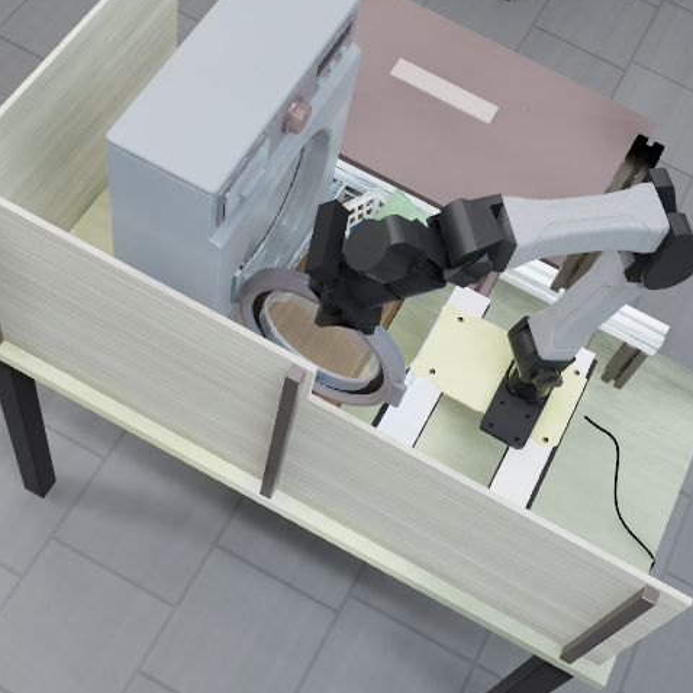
**please estimate depth for the washing machine soap drawer at (248, 183)
Measure in feet.**
The washing machine soap drawer at (248, 183) sits about 4.3 ft away.

**Which of the spot at (338, 2) and the spot at (15, 490) is at the greater distance from the camera?**
The spot at (15, 490) is the more distant one.

**Am I right that the spot at (564, 657) is closer to the camera than the spot at (461, 87), or not? Reply YES or NO.**
YES

